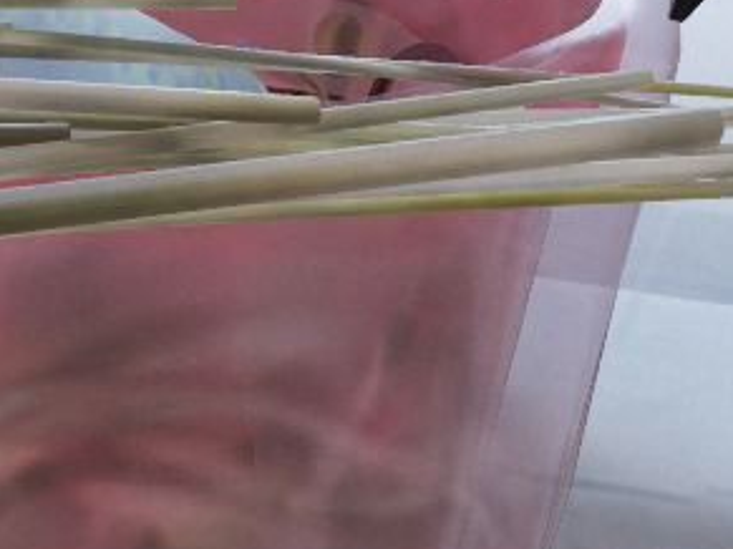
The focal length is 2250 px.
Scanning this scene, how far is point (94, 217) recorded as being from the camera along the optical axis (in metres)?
0.154

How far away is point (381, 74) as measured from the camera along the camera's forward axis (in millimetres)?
400

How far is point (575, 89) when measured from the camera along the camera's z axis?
0.282 m

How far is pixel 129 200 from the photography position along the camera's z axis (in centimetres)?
15.4

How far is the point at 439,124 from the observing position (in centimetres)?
29.8

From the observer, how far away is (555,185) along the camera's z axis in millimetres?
280

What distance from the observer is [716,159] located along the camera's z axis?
0.954ft
